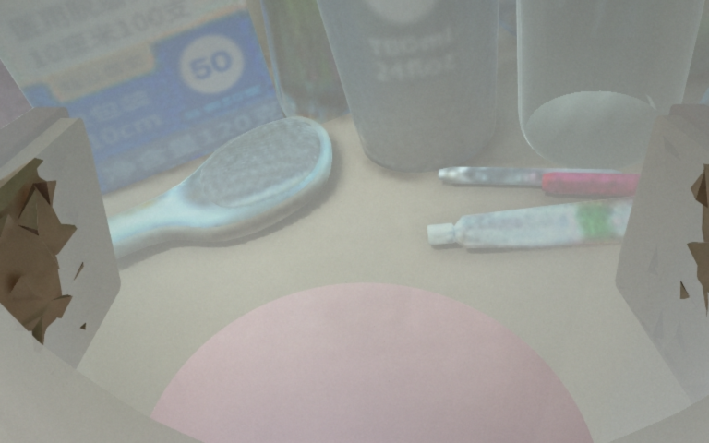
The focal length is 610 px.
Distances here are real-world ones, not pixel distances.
Operator: distance from pixel x=57, y=267 to pixel x=21, y=322?
Robot: It's about 0.7 cm.
Operator: what depth is pixel x=57, y=267 at
Robot: I'd estimate 5.7 cm.
Operator: How far do you reckon pixel x=24, y=206 is from pixel x=43, y=320?
Robot: Best guess: 1.1 cm.
Operator: distance camera pixel x=25, y=271
Robot: Depth: 5.3 cm.
Operator: Estimate the true distance between pixel x=33, y=175 and pixel x=25, y=271.
Robot: Roughly 0.9 cm.
Operator: I'm checking: pixel x=43, y=320 further than 9 cm from the camera?
Robot: No.
Operator: Give me the depth of pixel x=44, y=239.
Robot: 5.6 cm or so.
